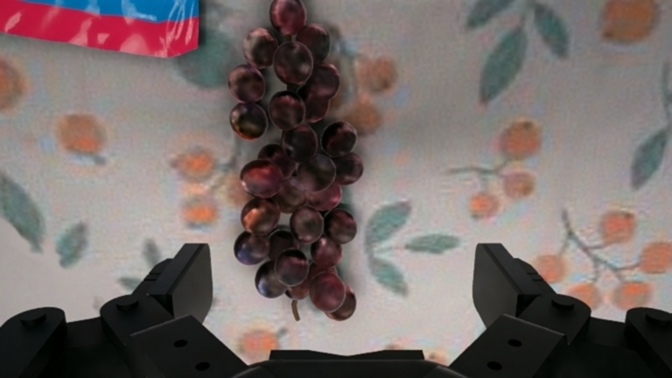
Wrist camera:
Query: How far is the surface at column 221, row 251 from where the picture was taken in mm?
Result: 281 mm
Query: Let me check the distance from the surface at column 3, row 86 to the surface at column 458, row 298. (in mm)
Result: 272 mm
Query: Looking at this photo, what's the depth of the surface at column 633, row 47 in mm?
Result: 252 mm
Query: Is the surface at column 361, row 235 at less than 400 mm from the camera?
Result: yes
Query: Along the viewing direction, how far away is the surface at column 3, row 86 in mm?
Result: 256 mm
